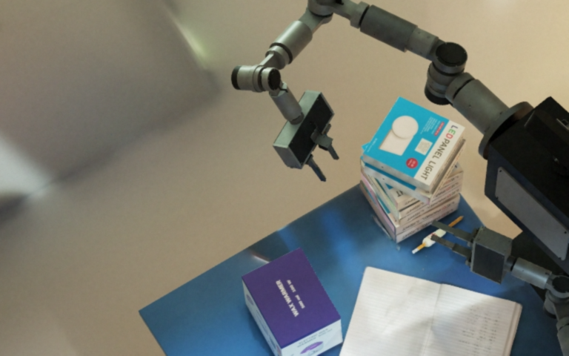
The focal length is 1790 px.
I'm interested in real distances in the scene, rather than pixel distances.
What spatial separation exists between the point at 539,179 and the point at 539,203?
56mm

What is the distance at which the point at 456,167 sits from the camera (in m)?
4.215

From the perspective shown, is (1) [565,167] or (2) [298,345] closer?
(1) [565,167]

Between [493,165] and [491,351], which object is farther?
[491,351]

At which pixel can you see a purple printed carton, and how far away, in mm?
[293, 316], 4081 mm

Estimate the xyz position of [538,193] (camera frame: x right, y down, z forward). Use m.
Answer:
(0.534, 0.034, 3.765)

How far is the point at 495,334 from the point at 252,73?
2.922ft

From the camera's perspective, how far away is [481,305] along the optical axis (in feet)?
13.907

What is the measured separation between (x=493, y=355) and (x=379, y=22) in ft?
2.743

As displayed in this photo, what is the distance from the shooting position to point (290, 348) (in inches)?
160.56

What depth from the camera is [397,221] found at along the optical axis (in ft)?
14.016

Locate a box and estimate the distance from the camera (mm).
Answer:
(447, 205), 4311 mm

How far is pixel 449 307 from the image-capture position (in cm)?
424.1

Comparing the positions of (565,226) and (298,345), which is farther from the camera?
(298,345)

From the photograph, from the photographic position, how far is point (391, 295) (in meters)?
4.264

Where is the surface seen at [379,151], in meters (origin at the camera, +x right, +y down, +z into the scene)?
(0.221, -0.061, 4.160)

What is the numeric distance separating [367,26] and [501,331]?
806mm

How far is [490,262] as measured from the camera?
4.025 meters

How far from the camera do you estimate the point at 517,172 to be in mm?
3782
